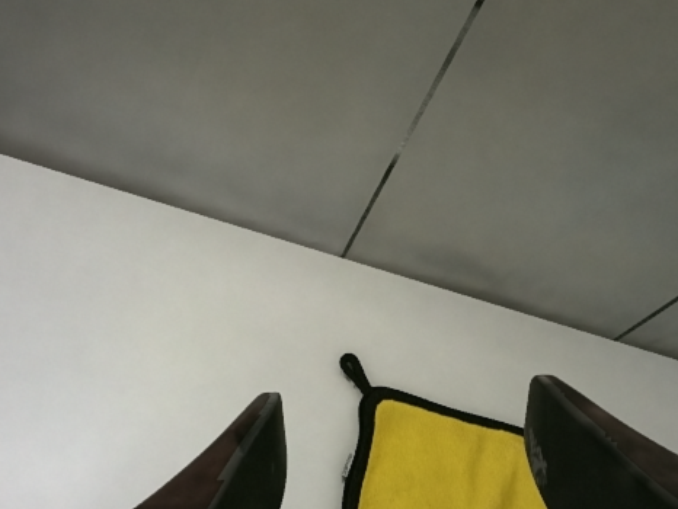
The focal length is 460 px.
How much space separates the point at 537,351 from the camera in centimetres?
52.6

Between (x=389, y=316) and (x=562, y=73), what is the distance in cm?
27.5

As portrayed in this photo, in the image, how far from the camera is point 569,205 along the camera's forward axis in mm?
455

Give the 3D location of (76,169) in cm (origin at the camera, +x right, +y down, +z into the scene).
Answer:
(-26.3, -8.5, 50.7)

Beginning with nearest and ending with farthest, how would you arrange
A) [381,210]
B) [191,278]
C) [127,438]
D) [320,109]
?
[127,438] < [320,109] < [191,278] < [381,210]

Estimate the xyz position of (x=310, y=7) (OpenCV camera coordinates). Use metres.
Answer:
(-0.019, -0.179, 0.352)

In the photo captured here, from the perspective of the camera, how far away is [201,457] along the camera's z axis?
0.277 ft

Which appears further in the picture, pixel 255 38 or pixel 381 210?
pixel 381 210

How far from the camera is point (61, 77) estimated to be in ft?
1.415

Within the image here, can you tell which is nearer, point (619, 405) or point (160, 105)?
point (160, 105)

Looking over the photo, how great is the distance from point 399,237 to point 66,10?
1.126 ft

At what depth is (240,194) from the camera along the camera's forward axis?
0.496 metres

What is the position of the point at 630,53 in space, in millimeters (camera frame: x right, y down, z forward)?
(223, -153, 340)

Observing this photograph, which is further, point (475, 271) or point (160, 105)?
point (475, 271)

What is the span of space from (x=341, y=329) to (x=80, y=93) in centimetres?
31.3

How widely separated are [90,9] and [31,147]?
17.9cm

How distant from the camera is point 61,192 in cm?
46.0

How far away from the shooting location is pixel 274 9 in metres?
0.357

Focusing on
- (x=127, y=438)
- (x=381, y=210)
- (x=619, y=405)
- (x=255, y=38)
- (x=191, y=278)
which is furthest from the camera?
(x=619, y=405)

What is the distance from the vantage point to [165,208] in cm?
48.6

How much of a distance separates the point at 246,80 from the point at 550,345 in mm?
442

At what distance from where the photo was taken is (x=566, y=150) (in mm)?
408

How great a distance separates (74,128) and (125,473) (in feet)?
1.043
